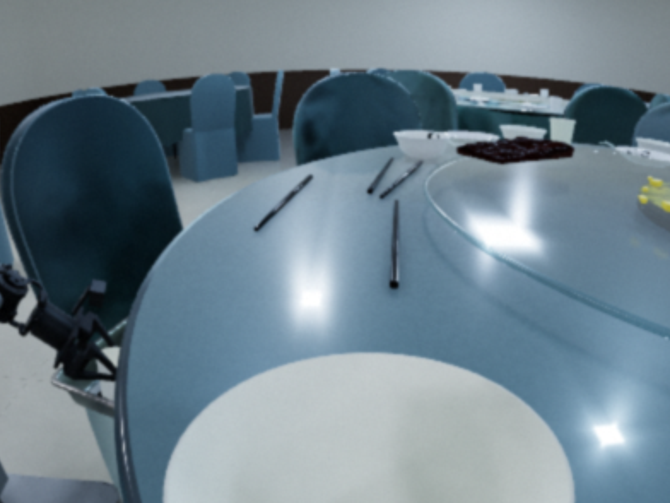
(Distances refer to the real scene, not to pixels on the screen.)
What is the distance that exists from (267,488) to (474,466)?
0.151 feet

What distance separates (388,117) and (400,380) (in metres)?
1.490

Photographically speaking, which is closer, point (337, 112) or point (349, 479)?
point (349, 479)

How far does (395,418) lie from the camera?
0.108 meters

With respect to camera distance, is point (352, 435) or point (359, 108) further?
point (359, 108)

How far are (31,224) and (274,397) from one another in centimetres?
82.8

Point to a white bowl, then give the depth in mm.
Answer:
(431, 141), 938 mm

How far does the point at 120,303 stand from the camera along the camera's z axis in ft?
3.044

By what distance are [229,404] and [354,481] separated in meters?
0.042

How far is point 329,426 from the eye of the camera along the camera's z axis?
109 millimetres

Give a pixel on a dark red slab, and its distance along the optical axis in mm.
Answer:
(563, 149), 876 mm

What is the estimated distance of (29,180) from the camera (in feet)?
2.469

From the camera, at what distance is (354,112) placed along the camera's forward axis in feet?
4.843

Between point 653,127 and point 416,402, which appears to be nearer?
point 416,402

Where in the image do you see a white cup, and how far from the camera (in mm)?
[429, 497], 110 mm

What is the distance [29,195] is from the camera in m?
0.752

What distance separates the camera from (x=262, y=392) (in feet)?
0.328

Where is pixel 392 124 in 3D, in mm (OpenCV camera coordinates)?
(175, -397, 1528)

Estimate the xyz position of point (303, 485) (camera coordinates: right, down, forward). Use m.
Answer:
(-0.008, 0.055, 0.110)

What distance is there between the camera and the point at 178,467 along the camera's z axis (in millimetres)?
77
